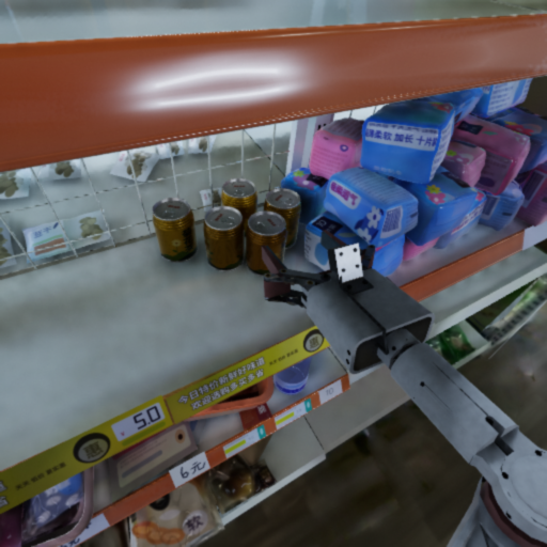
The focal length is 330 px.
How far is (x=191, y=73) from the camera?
0.514ft

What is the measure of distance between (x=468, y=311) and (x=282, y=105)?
100.9 centimetres

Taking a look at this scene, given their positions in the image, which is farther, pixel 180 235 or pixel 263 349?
pixel 180 235

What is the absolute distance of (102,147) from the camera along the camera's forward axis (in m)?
0.147

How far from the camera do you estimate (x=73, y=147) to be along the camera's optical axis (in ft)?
0.469

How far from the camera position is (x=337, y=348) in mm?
296

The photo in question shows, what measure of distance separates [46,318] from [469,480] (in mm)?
1446

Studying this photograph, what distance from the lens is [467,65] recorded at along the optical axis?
236mm

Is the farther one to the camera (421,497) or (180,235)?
(421,497)

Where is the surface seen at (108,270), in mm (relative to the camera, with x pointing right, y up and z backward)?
(-269, 4, -544)

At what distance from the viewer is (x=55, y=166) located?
674 mm

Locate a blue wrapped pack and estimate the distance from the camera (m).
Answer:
[384, 222], 0.464 m

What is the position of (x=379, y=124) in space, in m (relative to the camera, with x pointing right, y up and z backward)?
(0.146, 0.205, -0.460)

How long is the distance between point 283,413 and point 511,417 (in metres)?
1.189

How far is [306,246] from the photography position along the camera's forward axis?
22.09 inches

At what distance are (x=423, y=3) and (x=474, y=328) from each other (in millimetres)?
1610

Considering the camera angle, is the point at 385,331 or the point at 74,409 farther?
the point at 74,409

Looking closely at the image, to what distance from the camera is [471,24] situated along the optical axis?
22.7 centimetres
